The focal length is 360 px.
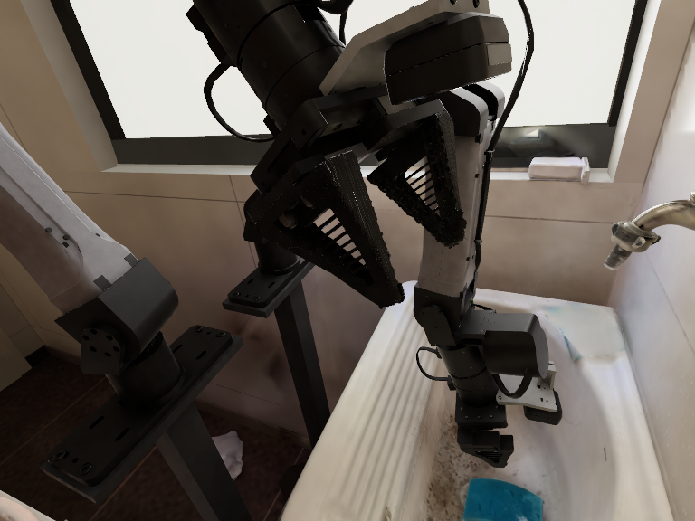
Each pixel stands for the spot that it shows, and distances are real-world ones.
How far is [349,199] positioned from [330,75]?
60 mm

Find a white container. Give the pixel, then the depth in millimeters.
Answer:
[571, 173], 589 millimeters

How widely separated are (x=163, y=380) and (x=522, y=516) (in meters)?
0.57

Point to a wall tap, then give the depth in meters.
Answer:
[645, 225], 0.305 meters

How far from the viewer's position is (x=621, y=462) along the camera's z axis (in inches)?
16.52

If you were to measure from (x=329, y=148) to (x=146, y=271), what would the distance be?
256mm

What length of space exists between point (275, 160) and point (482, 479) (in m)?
0.68

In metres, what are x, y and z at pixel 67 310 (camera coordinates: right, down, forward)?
(-0.243, 0.044, 0.314)

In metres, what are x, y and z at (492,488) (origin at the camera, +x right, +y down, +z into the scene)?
(0.246, 0.386, 0.612)

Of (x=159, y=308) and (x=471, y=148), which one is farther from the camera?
(x=159, y=308)

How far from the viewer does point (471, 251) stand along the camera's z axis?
1.291ft

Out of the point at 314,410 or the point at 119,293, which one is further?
the point at 314,410

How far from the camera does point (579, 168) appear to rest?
58.1 centimetres

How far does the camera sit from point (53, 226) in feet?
0.96

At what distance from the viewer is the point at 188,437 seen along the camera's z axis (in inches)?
17.14

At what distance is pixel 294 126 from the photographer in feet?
0.54

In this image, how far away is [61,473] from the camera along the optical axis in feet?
1.11

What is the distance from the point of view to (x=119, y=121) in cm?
105.8

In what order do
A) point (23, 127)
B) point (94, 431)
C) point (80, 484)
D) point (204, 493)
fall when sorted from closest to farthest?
point (80, 484) → point (94, 431) → point (204, 493) → point (23, 127)
